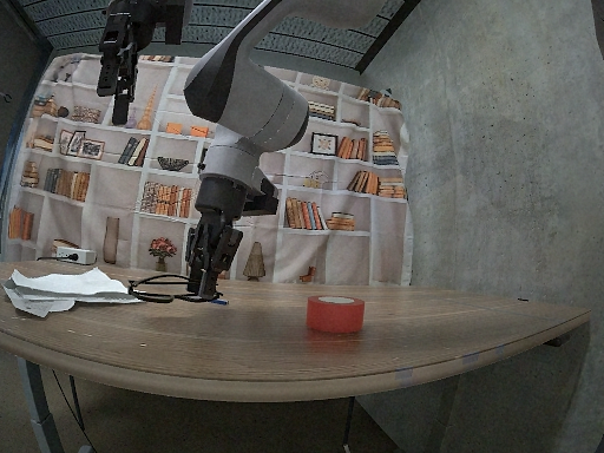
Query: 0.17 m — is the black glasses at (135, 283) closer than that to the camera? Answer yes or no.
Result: No
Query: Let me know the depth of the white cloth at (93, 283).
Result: Approximately 0.426 m
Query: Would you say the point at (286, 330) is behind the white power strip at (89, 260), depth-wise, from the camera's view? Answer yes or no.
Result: No
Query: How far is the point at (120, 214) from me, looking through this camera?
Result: Approximately 0.820 m
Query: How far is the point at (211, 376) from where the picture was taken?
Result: Approximately 0.205 m
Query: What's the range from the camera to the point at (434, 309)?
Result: Approximately 0.560 m
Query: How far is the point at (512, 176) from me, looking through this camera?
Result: Approximately 0.702 m
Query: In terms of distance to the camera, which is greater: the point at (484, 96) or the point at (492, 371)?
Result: The point at (484, 96)
